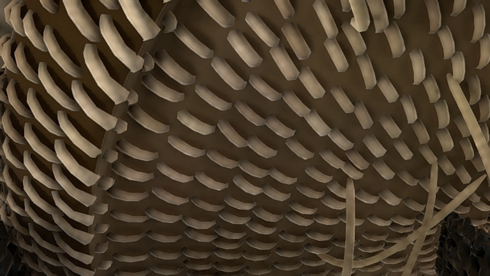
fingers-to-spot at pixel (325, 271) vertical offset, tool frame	down by 1.6 cm
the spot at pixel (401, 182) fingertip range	3.9 cm
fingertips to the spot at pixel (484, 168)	5.7 cm
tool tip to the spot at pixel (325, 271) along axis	0.8 cm
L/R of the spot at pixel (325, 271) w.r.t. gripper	right
